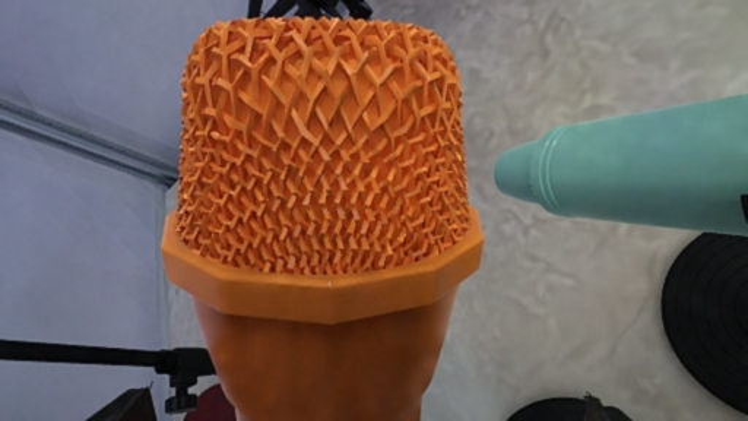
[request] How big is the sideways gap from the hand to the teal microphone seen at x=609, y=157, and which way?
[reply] 0.059 m right
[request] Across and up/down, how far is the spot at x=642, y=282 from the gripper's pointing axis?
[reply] 0.169 m right / 0.094 m down
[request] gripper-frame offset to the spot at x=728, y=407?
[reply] 0.194 m right / 0.128 m down / 0.109 m forward
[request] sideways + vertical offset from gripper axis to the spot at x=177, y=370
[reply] 0.147 m left / 0.169 m down
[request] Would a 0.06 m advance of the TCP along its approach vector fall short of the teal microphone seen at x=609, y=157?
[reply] No
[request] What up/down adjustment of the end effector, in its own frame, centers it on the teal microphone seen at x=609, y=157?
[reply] 0.044 m up
